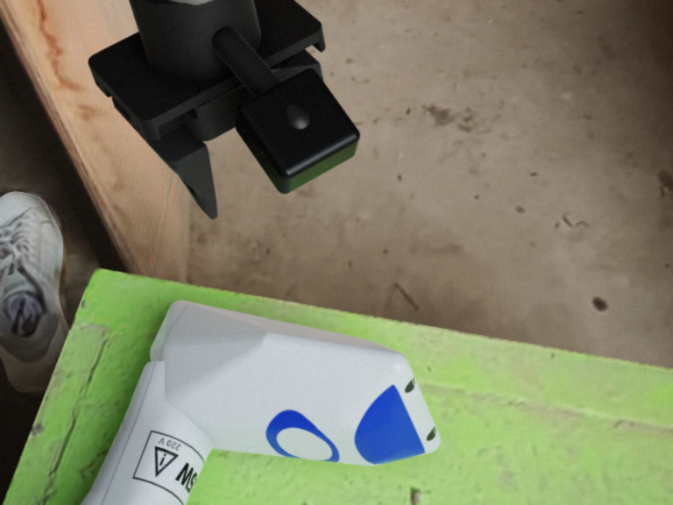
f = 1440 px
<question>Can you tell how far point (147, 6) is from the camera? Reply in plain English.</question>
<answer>Roughly 0.659 metres.</answer>
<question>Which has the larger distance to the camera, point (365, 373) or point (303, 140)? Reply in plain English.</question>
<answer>My answer is point (365, 373).</answer>
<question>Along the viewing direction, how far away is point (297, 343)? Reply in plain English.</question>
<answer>It's about 0.801 metres away.</answer>
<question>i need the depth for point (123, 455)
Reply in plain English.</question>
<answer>I'd estimate 0.835 metres.</answer>
